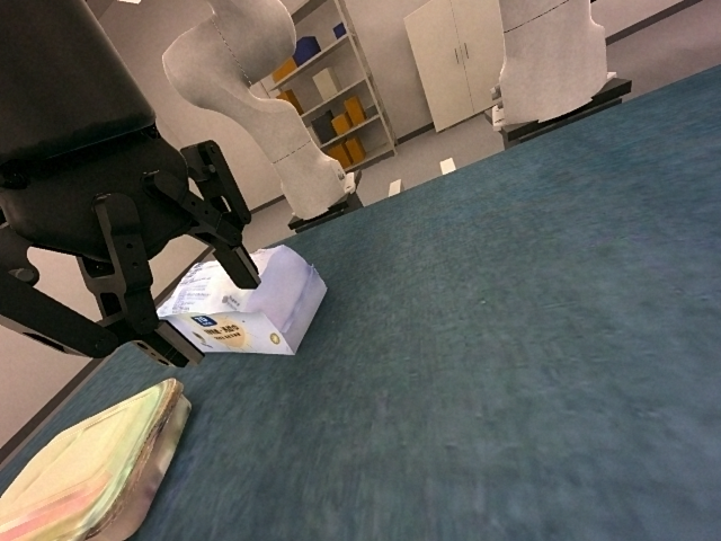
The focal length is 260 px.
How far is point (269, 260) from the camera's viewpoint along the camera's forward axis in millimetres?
301

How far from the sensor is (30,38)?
0.085 m

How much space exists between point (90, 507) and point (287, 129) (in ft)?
1.909

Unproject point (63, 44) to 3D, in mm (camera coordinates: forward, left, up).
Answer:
(91, 103, 78)

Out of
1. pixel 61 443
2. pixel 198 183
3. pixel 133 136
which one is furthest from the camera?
pixel 61 443

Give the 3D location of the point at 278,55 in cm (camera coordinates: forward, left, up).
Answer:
(49.9, 15.4, 40.4)

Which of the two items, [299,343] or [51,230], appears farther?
[299,343]

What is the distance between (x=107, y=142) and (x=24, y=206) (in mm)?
42

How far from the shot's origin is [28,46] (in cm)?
8.5

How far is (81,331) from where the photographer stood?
4.43 inches

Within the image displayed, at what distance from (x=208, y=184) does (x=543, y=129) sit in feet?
1.721

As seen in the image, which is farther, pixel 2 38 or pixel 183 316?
pixel 183 316

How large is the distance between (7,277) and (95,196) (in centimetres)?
4.3

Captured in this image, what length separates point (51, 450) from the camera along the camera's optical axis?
0.927 feet

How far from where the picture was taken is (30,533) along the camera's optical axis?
0.217 metres

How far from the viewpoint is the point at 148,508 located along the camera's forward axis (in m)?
0.237

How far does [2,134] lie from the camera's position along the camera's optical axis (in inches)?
3.43

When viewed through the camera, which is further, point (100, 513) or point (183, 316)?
point (183, 316)

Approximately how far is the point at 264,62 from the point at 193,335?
499 mm

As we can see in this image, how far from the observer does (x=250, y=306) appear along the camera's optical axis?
10.37 inches

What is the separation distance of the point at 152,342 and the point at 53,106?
0.108 m

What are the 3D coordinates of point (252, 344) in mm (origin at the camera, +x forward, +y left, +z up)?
(330, 134, -92)

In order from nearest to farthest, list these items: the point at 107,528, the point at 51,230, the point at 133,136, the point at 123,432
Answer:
1. the point at 51,230
2. the point at 133,136
3. the point at 107,528
4. the point at 123,432
